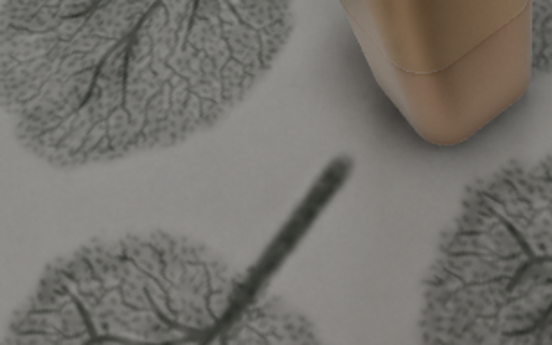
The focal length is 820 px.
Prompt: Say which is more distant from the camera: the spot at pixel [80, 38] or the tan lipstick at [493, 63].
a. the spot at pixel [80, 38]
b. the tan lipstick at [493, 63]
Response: a

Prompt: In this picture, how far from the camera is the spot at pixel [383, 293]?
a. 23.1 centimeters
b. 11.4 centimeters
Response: b

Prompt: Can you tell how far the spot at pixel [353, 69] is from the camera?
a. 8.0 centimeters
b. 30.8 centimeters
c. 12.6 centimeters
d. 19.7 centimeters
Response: c

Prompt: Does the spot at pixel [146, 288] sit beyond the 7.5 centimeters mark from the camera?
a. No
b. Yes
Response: b

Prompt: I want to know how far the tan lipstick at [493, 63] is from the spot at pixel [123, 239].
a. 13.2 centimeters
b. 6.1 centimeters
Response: b

